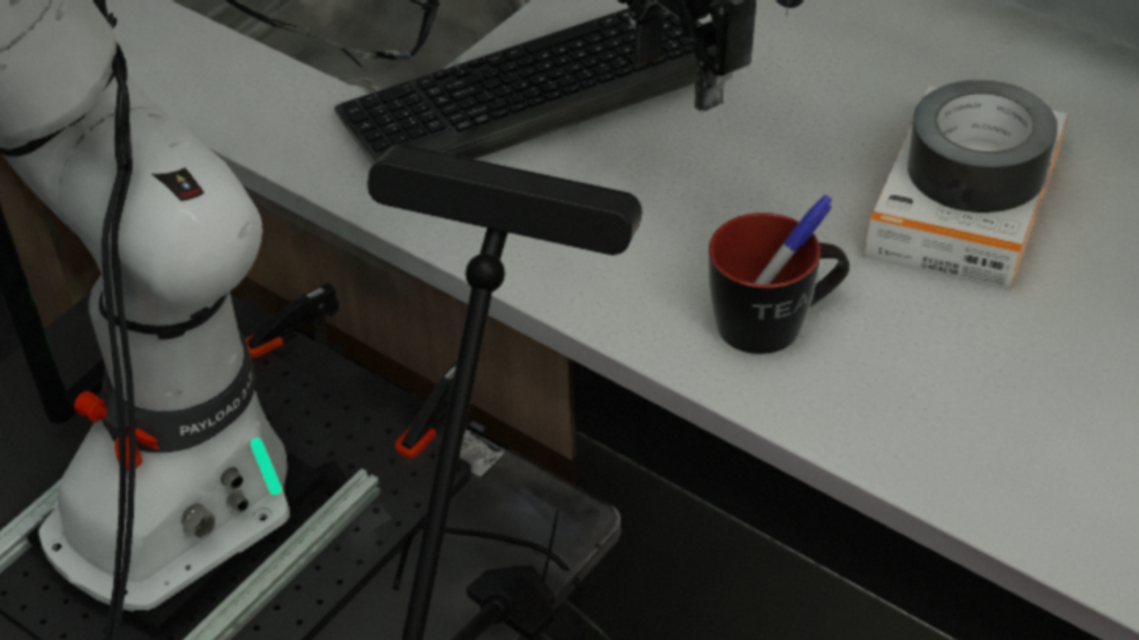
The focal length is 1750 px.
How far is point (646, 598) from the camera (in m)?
1.70
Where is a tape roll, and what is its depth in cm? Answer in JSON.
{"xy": [931, 158], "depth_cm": 145.2}
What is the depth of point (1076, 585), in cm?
126.1
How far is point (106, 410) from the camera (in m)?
1.40
